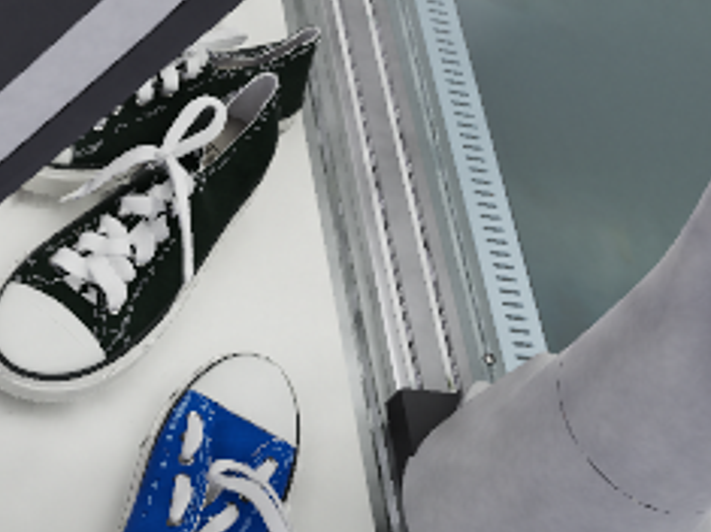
* **depth to the black shoe seen at 74,315:** 725 mm
* **camera-to-blue shoe seen at 189,512 distance:** 657 mm
* **camera depth of the surface at 313,155:** 958 mm
* **the surface at 291,43 vs the surface at 34,4 nearer camera:** the surface at 34,4
* **farthest of the surface at 307,52 and the surface at 261,439:** the surface at 307,52
* **the surface at 92,476 distance from viewpoint:** 718 mm
* **straight-line distance the blue shoe seen at 189,512 to the surface at 291,43:** 381 mm
